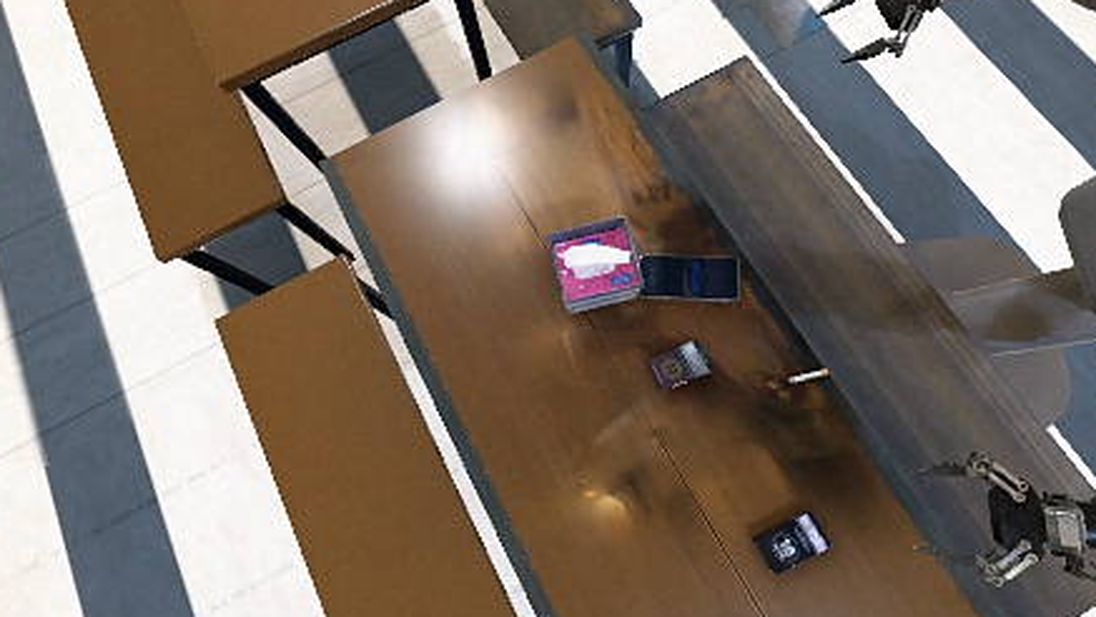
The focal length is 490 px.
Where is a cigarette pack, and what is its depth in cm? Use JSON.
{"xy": [781, 548], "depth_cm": 73.3}
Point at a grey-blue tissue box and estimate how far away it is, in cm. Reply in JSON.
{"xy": [610, 226], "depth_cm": 82.9}
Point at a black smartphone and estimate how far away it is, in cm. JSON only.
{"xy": [670, 284], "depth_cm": 85.4}
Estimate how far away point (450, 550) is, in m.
1.069
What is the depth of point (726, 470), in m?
0.786
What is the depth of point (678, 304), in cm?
85.6
